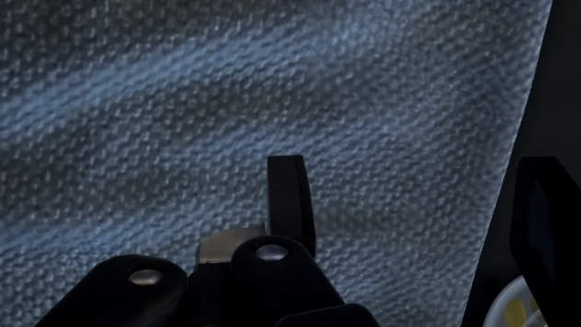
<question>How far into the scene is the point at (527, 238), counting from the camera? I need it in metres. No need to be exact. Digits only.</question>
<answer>0.17</answer>
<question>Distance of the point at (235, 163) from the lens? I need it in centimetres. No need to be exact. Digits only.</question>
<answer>31</answer>
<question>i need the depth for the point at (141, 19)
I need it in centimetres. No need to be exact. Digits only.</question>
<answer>27</answer>
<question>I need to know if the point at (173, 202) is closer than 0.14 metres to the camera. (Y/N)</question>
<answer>N</answer>
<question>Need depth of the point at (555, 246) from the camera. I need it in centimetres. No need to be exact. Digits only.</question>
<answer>15</answer>
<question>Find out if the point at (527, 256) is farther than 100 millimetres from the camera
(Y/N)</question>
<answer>Y</answer>
